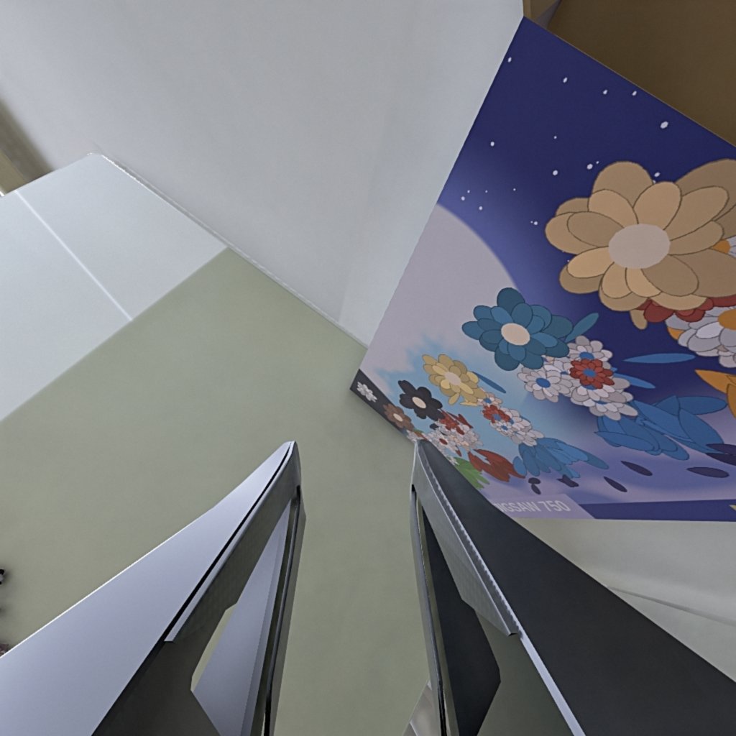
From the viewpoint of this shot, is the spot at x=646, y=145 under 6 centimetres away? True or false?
false
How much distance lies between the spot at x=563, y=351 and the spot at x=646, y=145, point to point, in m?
I get 0.106 metres.
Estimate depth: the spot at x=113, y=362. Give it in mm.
Depth: 410 millimetres.
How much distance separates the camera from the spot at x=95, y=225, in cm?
About 47.4 centimetres from the camera.
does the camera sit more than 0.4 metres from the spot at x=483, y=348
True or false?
false
